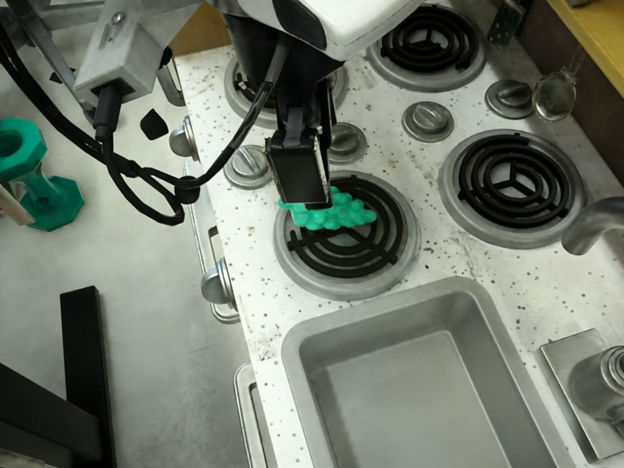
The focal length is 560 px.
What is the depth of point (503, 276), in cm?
49.8
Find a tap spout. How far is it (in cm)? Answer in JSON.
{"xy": [601, 214], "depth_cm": 33.2}
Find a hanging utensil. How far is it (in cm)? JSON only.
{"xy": [552, 106], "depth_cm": 51.4}
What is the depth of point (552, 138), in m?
0.573
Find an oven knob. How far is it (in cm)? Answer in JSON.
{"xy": [179, 137], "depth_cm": 63.5}
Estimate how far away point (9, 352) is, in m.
1.069
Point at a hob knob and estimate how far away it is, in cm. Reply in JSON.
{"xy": [426, 117], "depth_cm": 57.6}
